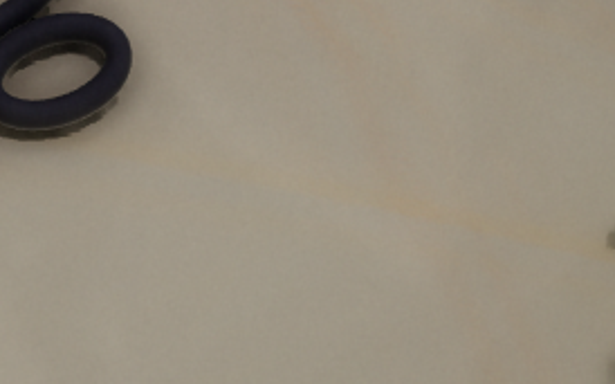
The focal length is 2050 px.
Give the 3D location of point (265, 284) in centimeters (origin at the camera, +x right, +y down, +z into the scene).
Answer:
(-1.3, 3.0, 66.0)

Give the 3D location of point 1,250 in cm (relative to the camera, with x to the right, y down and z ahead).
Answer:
(-9.7, 1.9, 64.9)

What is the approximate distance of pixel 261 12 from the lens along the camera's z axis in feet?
2.239

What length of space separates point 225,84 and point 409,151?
2.54 inches

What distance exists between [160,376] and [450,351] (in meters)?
0.094

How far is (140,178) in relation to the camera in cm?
66.2

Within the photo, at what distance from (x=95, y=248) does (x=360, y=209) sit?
0.088m

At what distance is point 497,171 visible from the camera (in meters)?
0.682

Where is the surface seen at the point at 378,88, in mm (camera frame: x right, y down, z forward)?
(23, -34, 682)

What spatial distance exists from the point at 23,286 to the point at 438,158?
0.143 meters

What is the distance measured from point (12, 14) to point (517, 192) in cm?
17.6

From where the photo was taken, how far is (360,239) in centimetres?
66.9

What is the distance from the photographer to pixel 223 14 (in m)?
0.680

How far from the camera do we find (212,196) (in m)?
0.664

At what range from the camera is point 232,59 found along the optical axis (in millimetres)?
677

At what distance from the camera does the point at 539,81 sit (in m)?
0.692

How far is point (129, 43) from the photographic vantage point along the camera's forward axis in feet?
2.159
